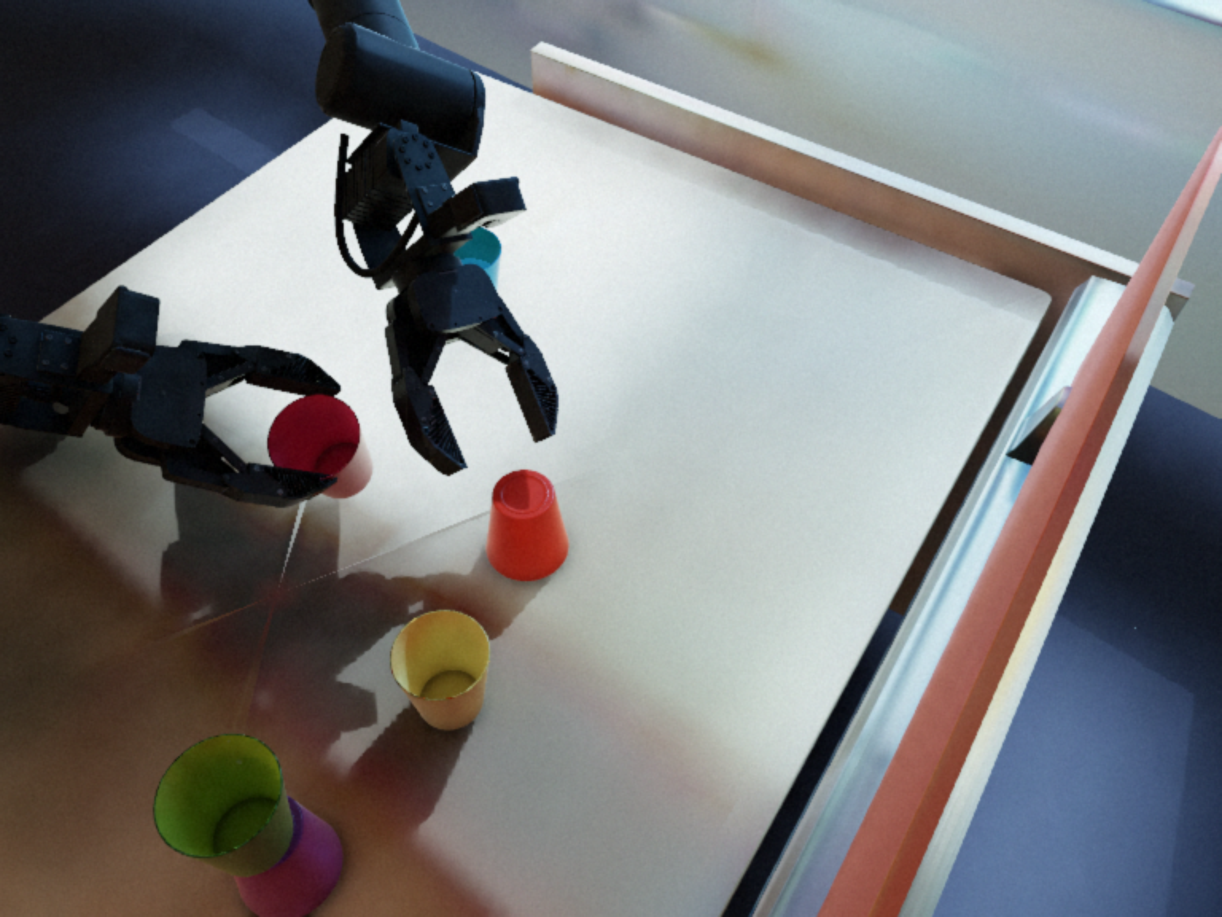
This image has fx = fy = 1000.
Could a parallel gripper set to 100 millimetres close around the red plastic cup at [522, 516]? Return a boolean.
true
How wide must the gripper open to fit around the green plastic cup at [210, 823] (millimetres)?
88
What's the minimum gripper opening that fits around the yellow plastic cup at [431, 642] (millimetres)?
76
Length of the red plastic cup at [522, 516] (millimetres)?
101
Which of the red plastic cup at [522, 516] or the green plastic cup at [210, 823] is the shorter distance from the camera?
green plastic cup
